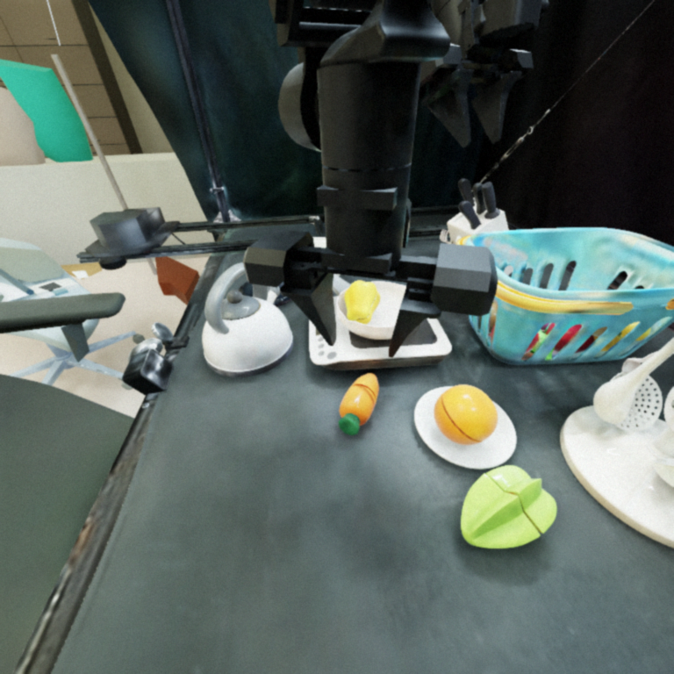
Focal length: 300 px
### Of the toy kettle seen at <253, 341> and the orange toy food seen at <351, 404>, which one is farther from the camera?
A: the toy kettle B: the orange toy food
A

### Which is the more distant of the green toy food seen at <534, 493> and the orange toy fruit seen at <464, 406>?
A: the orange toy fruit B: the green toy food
A

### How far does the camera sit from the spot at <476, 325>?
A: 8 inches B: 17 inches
B

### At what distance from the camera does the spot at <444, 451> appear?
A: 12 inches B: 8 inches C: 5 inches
A

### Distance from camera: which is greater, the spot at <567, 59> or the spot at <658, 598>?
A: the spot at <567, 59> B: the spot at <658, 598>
A

